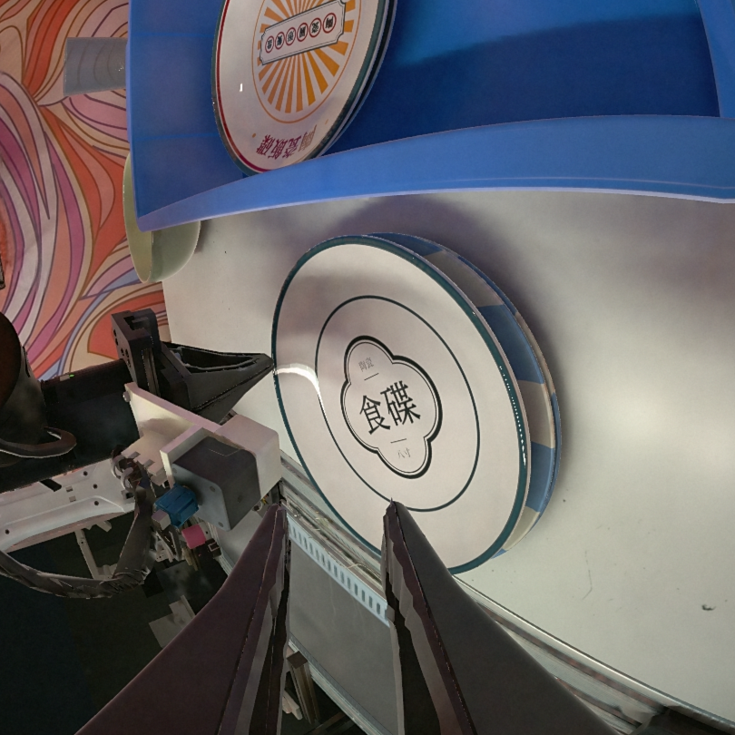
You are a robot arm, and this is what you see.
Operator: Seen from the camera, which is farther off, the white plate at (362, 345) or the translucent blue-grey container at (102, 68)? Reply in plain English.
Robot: From the camera's viewpoint, the farther of the white plate at (362, 345) and the translucent blue-grey container at (102, 68) is the translucent blue-grey container.
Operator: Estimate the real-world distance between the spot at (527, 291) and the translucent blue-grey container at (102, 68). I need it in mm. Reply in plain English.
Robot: The distance from the spot at (527, 291) to the translucent blue-grey container at (102, 68) is 529 millimeters.
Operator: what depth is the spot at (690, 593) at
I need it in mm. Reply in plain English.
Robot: The depth of the spot at (690, 593) is 135 millimeters.
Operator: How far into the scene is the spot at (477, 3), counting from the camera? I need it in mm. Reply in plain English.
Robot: From the lens, the spot at (477, 3) is about 128 millimeters away.
